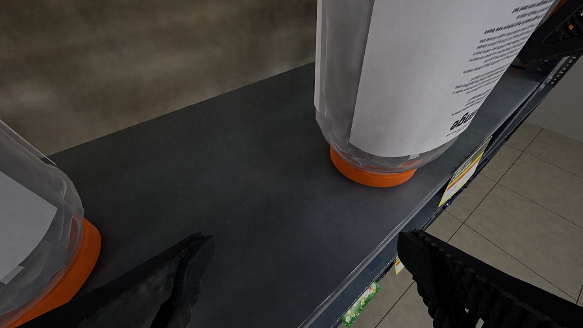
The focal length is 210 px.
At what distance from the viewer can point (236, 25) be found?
67.1 centimetres

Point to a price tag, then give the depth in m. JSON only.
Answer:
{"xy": [458, 180], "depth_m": 0.273}

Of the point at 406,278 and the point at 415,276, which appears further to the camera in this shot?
the point at 406,278

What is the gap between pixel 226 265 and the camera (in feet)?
0.623

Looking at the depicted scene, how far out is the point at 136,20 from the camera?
0.535 meters

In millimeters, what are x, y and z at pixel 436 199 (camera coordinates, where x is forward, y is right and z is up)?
(654, 466, -112)

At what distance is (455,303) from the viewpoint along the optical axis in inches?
2.64

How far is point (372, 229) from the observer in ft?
0.666

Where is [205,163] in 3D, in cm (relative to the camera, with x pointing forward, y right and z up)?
(28.1, -11.3, 0.2)

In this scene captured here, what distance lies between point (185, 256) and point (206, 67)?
2.473ft

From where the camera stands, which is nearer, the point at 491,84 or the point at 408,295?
the point at 491,84

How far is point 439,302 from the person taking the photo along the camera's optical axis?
0.224 feet

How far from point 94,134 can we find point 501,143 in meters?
2.101

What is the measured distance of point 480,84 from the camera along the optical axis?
0.134 meters

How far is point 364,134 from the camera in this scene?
0.538 ft

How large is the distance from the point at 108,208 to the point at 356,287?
20.17 inches

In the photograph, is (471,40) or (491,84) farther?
(491,84)

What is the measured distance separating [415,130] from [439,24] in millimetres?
68
